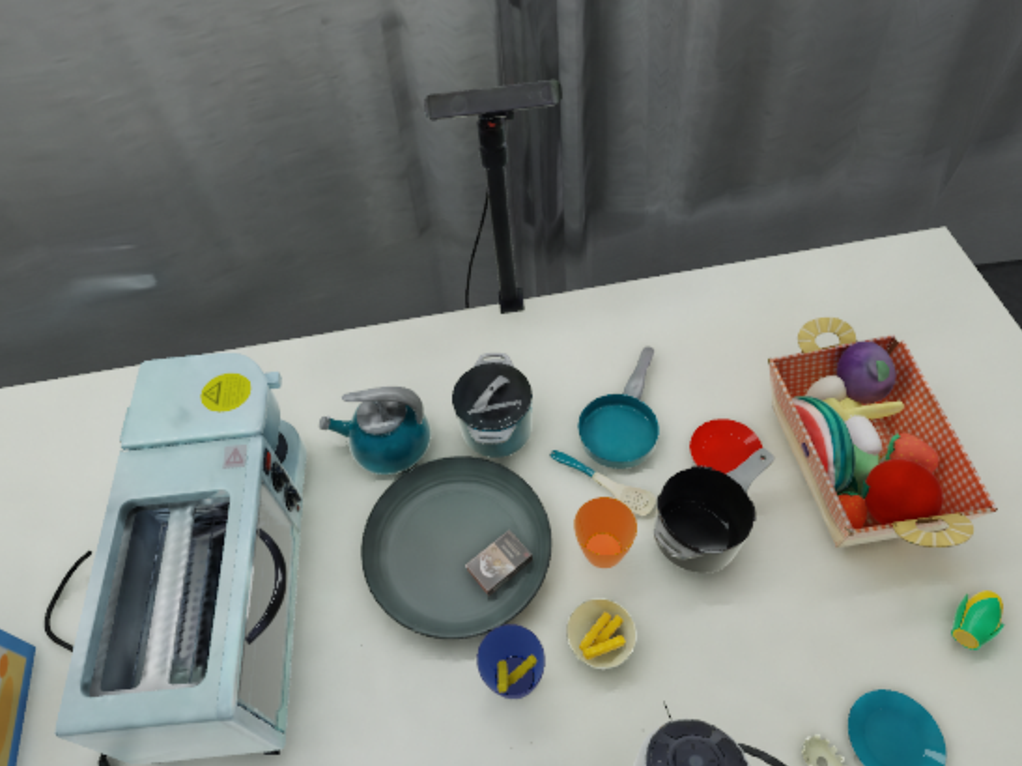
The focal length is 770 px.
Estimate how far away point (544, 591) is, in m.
0.99
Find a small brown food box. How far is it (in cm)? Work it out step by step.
Pixel: (509, 563)
Edge pixels: (476, 581), (521, 543)
Size in pixels = sqrt((521 - 476)^2 + (581 - 543)^2) = 59 px
Physical size ≈ 7.6 cm
Depth = focal length * physical size / size in pixels = 770 * 7.6 / 59 = 99.2 cm
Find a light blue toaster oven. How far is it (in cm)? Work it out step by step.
Pixel: (191, 430)
Edge pixels: (168, 761), (199, 355)
Size in pixels = sqrt((199 - 168)^2 + (761 - 355)^2) = 407 px
Physical size ≈ 47.3 cm
Depth = focal length * physical size / size in pixels = 770 * 47.3 / 407 = 89.5 cm
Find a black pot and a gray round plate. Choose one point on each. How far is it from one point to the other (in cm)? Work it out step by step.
Black pot: pixel (699, 540), depth ≈ 100.2 cm
Gray round plate: pixel (440, 529), depth ≈ 104.9 cm
Offset across the image ≈ 34.1 cm
Depth offset = 104.9 - 100.2 = 4.7 cm
Distance = sqrt(offset across the image^2 + depth offset^2) = sqrt(34.1^2 + 4.7^2) = 34.4 cm
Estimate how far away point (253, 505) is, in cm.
88.1
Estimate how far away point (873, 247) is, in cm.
127.4
